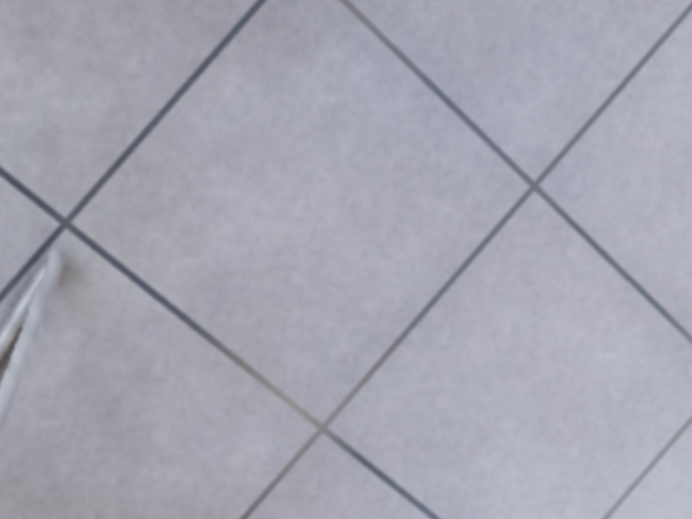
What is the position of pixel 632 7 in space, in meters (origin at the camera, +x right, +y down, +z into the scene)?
(0.264, -0.232, 1.136)

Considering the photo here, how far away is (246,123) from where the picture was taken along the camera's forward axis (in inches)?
42.30

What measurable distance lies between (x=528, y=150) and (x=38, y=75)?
43.8 centimetres

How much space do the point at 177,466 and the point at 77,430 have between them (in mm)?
95

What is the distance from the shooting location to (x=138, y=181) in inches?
41.86

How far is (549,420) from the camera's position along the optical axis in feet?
3.953

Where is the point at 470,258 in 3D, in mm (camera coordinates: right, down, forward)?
(116, -1, 1150)

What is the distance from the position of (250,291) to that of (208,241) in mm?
59

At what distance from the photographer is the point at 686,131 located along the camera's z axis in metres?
1.175

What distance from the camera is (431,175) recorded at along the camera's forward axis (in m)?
1.124

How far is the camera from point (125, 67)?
3.416ft

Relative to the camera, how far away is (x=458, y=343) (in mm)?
1164

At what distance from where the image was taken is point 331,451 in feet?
3.795

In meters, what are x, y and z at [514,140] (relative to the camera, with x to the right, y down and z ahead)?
(0.155, -0.110, 1.136)

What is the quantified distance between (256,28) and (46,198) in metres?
0.227

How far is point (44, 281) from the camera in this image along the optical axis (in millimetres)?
987
